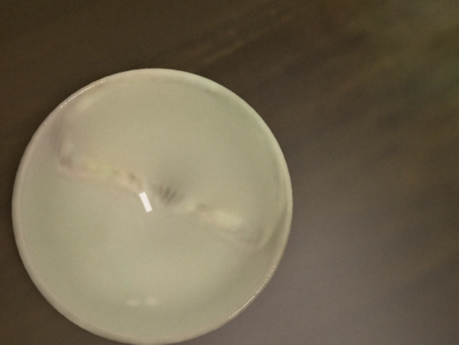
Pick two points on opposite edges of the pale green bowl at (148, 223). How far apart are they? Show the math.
True span ~ 10.8 cm
Opposite edges: (53, 306), (251, 107)
Apparent span = sqrt((251 - 53)**2 + (306 - 107)**2) = 281 px
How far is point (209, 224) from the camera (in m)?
0.367
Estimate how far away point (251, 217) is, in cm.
35.9
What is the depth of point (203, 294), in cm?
35.0
